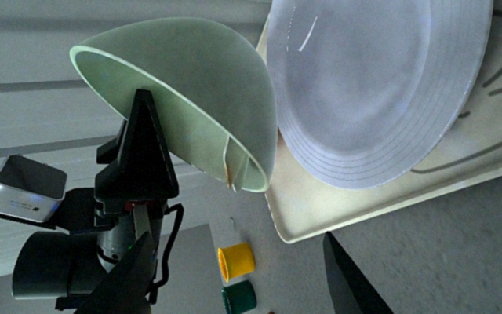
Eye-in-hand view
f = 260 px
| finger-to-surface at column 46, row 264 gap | 21.6 centimeters |
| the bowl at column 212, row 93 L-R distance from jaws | left: 1.1 centimeters |
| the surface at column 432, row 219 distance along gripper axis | 5.3 centimeters |
